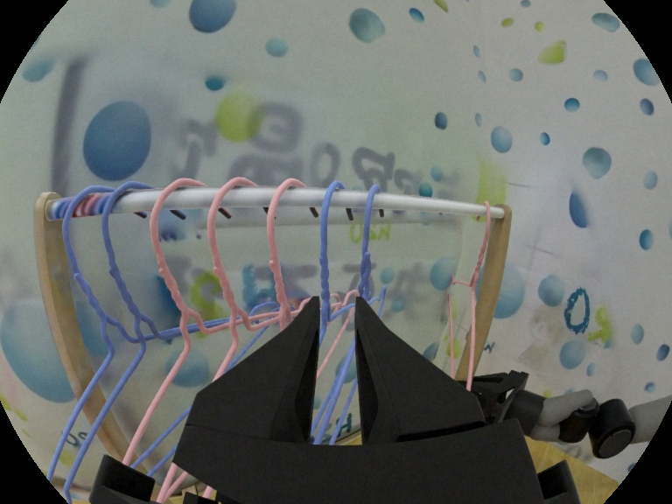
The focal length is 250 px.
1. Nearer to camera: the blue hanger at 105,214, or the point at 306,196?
The blue hanger at 105,214 is in front.
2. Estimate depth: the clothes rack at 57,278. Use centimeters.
It's roughly 8.7 cm from the lens.
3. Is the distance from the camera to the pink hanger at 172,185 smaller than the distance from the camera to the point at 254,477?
no
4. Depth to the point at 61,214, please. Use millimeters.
Roughly 81 mm.
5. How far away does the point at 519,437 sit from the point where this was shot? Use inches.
Approximately 1.2 in.
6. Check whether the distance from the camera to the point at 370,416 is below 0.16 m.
yes
